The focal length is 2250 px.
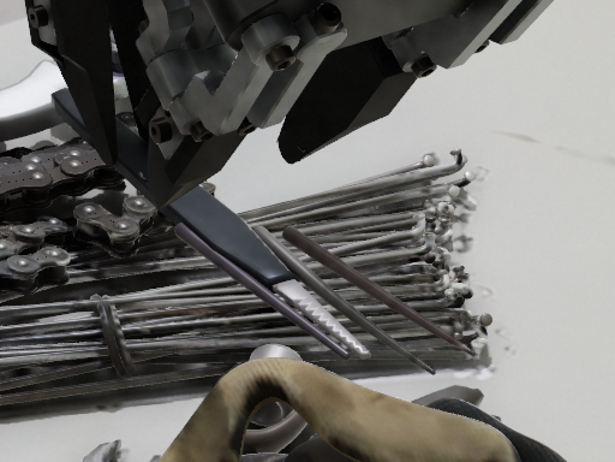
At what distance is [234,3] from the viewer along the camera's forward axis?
1.390ft

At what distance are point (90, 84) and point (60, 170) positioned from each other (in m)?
0.137

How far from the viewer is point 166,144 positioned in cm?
50.0

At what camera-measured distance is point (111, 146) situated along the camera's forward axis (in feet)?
1.903

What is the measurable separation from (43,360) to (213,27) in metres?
0.211

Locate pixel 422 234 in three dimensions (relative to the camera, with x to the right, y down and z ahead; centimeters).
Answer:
(3.7, 0.1, 72.6)

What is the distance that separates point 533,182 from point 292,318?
26.3cm

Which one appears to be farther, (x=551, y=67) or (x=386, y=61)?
(x=551, y=67)

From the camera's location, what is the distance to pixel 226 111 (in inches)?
17.70

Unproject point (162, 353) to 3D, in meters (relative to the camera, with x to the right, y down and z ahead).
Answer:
(-0.043, 0.036, 0.673)

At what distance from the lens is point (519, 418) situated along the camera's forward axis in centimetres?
68.6

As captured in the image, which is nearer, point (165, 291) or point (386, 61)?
point (386, 61)

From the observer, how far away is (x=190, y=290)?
682mm

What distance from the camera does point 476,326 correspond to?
0.697m

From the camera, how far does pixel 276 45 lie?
1.393ft

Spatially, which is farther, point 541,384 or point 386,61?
point 541,384

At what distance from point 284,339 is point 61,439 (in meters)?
0.074

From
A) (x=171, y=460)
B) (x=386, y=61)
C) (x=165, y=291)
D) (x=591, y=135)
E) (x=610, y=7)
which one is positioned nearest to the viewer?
(x=386, y=61)

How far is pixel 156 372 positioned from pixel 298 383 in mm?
110

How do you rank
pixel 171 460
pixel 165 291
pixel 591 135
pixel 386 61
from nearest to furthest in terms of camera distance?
pixel 386 61 → pixel 171 460 → pixel 165 291 → pixel 591 135

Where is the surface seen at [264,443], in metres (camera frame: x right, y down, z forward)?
(-0.012, 0.061, 0.651)

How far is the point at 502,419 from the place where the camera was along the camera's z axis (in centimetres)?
68.5
